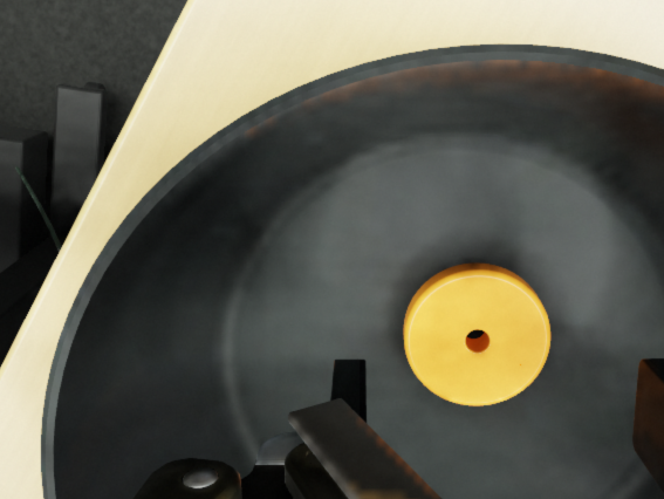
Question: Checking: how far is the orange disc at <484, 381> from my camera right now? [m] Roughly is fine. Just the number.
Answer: 0.20

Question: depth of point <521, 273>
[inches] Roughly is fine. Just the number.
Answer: 8

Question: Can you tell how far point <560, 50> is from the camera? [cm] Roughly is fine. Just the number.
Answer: 12

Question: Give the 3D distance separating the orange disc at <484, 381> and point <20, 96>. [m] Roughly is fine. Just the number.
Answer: 1.19

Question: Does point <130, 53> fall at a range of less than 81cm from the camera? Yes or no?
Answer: No

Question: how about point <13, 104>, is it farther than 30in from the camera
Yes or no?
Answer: Yes

